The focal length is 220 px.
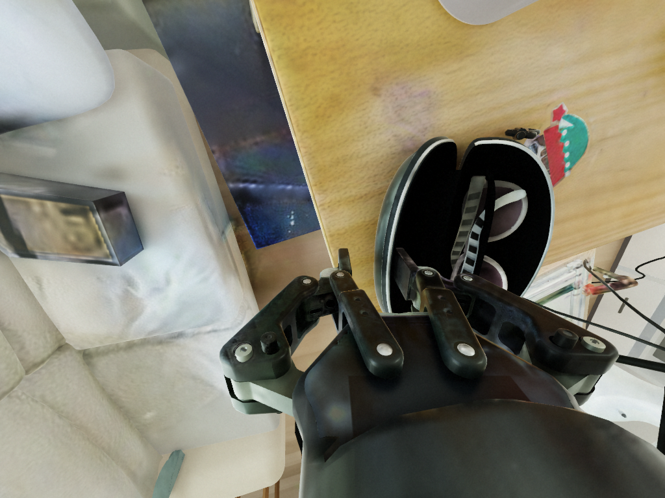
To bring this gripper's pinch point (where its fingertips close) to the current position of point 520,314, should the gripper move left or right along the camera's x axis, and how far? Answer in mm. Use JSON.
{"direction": "right", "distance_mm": 51}

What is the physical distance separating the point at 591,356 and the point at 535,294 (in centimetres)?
71.4

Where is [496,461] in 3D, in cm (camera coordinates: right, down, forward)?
(2.2, 2.8, 3.0)

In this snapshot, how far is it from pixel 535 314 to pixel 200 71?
752mm

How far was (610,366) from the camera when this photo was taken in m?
0.075

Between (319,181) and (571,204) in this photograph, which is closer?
(319,181)

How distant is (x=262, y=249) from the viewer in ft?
3.793

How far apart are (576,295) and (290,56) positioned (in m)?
0.917

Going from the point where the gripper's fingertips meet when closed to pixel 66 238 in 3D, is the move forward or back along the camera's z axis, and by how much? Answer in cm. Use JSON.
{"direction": "forward", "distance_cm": 39.8}

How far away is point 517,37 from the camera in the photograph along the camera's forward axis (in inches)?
6.23

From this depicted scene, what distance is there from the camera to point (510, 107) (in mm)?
177

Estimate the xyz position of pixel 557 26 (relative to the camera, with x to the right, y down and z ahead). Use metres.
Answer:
(0.161, -0.159, 0.160)

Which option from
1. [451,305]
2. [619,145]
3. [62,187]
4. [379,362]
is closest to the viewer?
[379,362]

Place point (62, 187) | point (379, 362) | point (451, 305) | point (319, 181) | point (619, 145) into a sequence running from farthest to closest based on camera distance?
point (62, 187) > point (619, 145) > point (319, 181) > point (451, 305) > point (379, 362)

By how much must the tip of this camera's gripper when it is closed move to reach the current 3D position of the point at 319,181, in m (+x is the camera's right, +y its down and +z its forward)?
(-0.038, -0.060, 0.001)

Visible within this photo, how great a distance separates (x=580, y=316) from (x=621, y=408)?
1.229ft

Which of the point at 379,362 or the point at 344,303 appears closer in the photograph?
the point at 379,362

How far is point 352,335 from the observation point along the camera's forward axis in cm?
8.5

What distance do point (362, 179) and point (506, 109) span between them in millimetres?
126

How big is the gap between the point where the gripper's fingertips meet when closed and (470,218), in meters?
0.096

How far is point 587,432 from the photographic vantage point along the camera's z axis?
0.033 m

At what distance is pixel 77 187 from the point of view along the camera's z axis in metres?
0.605

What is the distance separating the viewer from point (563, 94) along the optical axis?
18.1 centimetres

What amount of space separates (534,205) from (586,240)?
0.152m

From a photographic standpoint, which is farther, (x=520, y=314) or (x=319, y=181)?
(x=319, y=181)

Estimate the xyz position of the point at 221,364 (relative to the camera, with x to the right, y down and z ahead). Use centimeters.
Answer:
(-3.7, 3.8, 7.5)

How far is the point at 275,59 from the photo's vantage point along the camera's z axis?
5.44 inches
